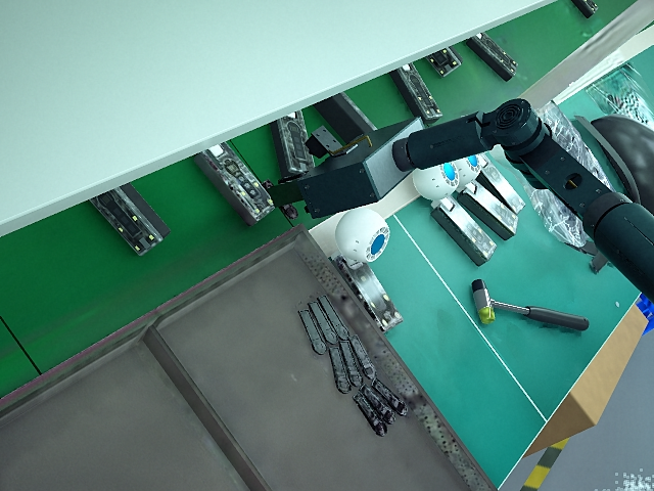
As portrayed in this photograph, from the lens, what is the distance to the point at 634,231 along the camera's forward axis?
787 millimetres

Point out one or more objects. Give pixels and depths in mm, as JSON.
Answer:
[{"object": "white round-headed gadget", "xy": [441, 180], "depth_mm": 1312}, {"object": "flat round-ended strip", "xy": [322, 299], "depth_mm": 1116}]

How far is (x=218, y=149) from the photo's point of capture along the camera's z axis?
1124 millimetres

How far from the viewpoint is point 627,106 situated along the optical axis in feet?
6.566

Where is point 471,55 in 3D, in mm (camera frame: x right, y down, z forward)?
(257, -337, 1700)

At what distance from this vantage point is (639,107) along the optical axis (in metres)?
2.041

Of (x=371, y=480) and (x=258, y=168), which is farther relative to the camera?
(x=258, y=168)

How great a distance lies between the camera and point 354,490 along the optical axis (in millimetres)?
1004

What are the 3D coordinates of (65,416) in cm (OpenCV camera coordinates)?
(-22.9, 15.0, 83.9)

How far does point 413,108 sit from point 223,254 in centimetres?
51.3

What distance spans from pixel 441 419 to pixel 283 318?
22.5 centimetres

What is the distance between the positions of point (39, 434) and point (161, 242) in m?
0.278

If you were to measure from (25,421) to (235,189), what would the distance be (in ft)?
1.294

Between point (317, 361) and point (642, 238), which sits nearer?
point (642, 238)

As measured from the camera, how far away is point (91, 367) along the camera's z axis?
874 millimetres

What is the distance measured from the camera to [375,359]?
112.4cm

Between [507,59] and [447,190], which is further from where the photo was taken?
[507,59]

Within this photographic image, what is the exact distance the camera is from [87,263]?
0.956 meters
